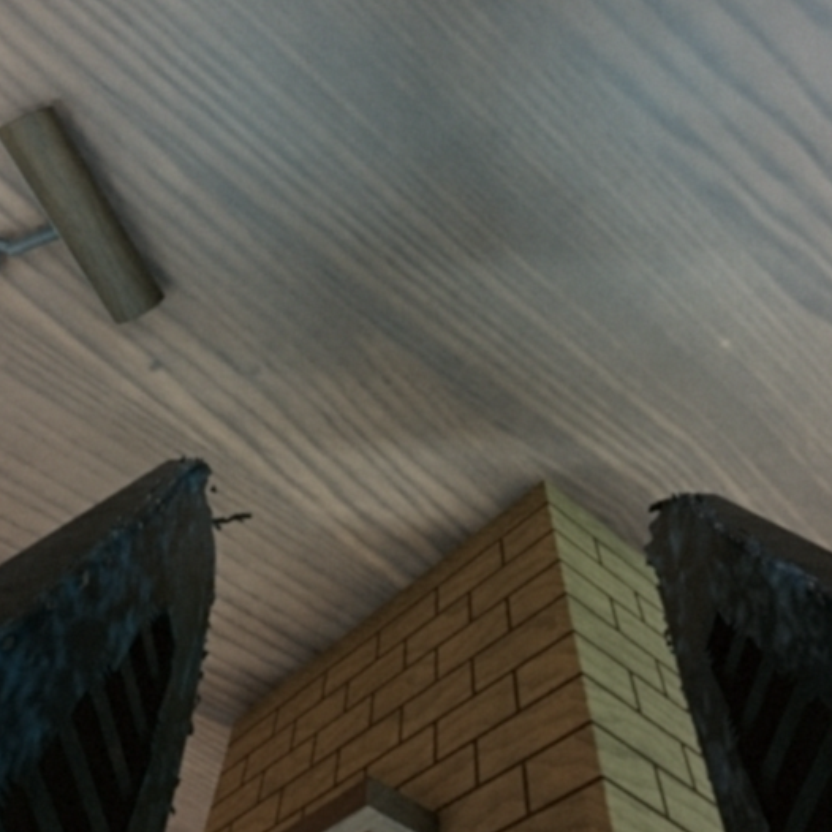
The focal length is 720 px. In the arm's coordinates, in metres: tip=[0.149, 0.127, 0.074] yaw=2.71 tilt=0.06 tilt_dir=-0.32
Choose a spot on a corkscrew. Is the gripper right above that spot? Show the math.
Corkscrew: pixel (38, 136)
Spot straight below the gripper: (443, 213)
Error right in the picture ≈ -0.107 m
Error up in the picture ≈ 0.024 m
Picture right, in the arm's axes = (cos(yaw), sin(yaw)) = (cos(2.71), sin(2.71)) = (-0.908, 0.418)
Picture up, in the arm's axes = (-sin(yaw), cos(yaw)) = (-0.418, -0.908)
Move = error right * picture right + error up * picture up = -0.107 * (-0.908, 0.418) + 0.024 * (-0.418, -0.908) = (0.087, -0.067) m
Target = tip + move = (0.149, 0.127) + (0.087, -0.067) = (0.236, 0.060) m
Length of the move = sqrt(0.087^2 + (-0.067)^2) = 0.110 m
Lined up (within 0.02 m)? 0.110 >= 0.02, so no
